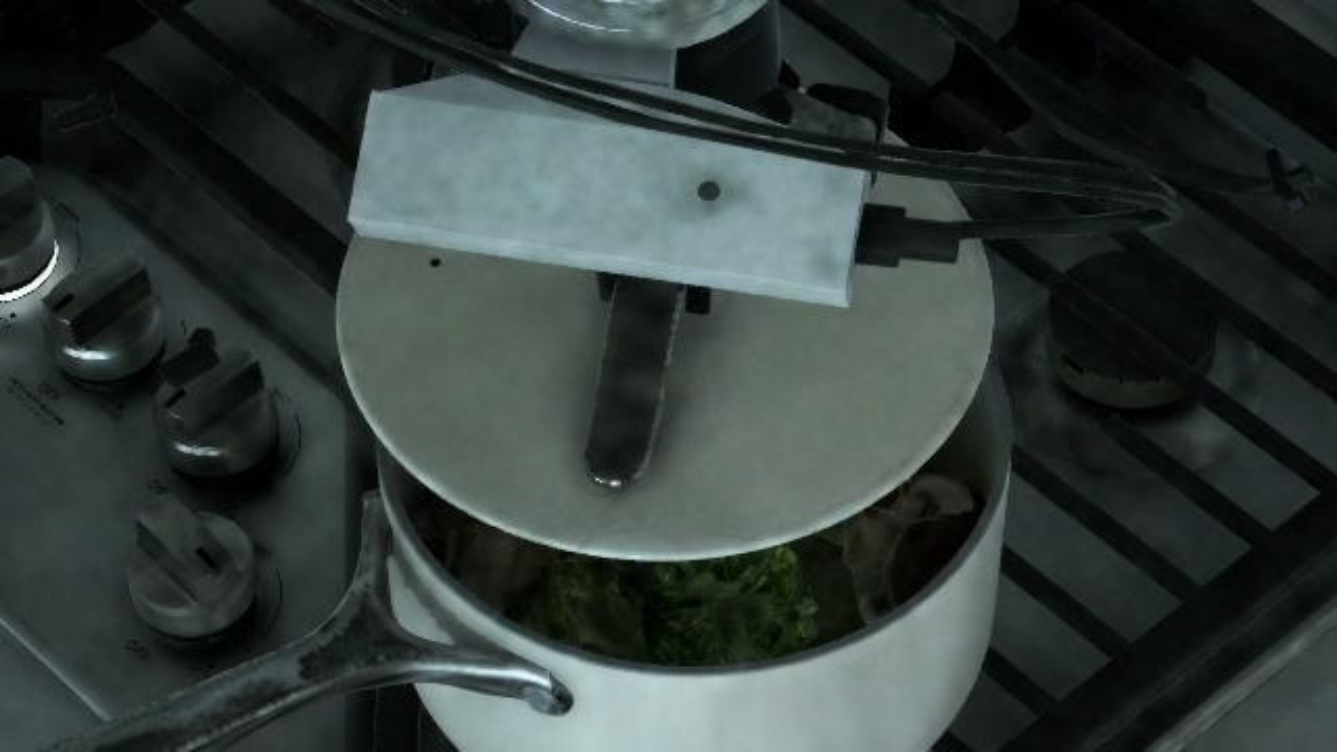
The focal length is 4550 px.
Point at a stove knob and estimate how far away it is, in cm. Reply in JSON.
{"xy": [78, 316], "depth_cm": 160.4}
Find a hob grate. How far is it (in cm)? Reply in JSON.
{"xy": [1087, 719], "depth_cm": 149.3}
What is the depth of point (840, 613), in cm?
150.6
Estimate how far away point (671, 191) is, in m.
1.182
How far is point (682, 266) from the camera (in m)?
1.179
